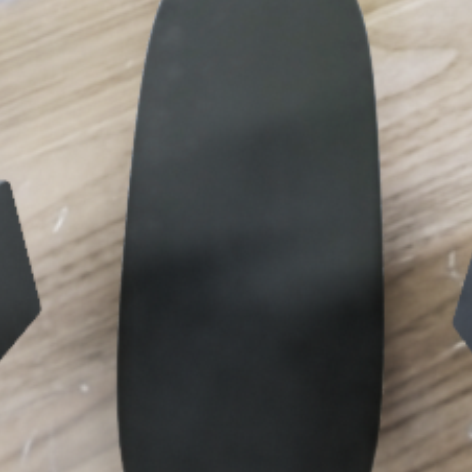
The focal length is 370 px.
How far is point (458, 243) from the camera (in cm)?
12.2
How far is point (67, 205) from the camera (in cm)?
12.9
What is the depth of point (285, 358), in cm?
8.2
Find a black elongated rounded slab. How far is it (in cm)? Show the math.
Pixel: (241, 402)
Endpoints: (123, 251), (383, 251)
Apparent span = 383 - 123 = 260 px
Physical span ≈ 6.2 cm
Depth = focal length · physical span / apparent span = 370 · 6.2 / 260 = 8.8 cm
